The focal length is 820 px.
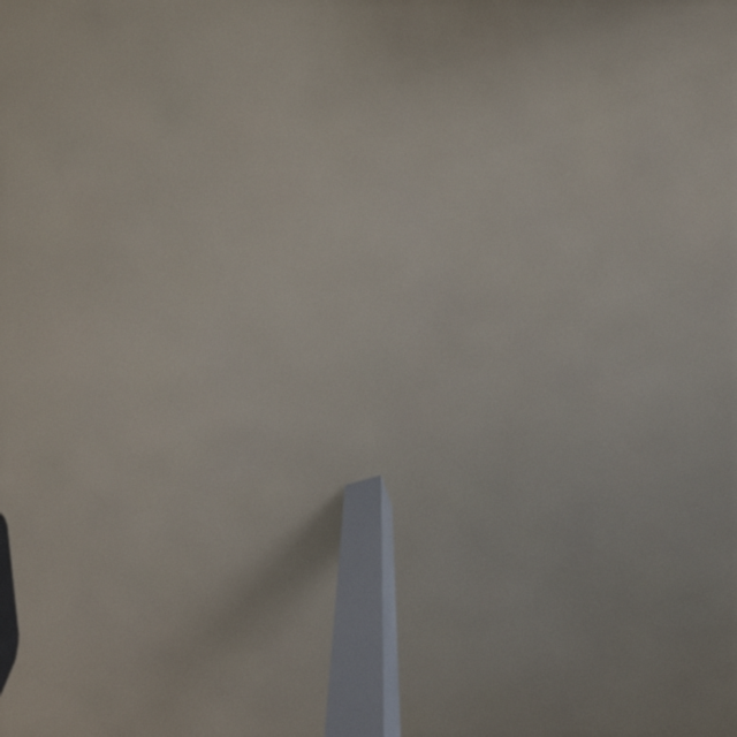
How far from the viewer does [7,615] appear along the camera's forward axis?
0.244 feet

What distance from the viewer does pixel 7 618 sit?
7.4cm

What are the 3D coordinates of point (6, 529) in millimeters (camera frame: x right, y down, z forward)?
(-33, 15, 74)

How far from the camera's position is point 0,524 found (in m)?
0.073

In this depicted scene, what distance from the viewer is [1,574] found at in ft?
0.240

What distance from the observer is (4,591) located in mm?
74

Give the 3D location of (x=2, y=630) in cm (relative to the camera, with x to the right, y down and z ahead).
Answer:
(-3.3, 2.3, 7.3)

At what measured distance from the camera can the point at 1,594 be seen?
0.240 ft

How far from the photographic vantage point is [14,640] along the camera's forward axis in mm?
76

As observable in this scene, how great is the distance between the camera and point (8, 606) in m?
0.075

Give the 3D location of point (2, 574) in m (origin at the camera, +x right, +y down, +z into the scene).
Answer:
(-0.033, 0.018, 0.073)

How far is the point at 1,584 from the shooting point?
7.3 centimetres
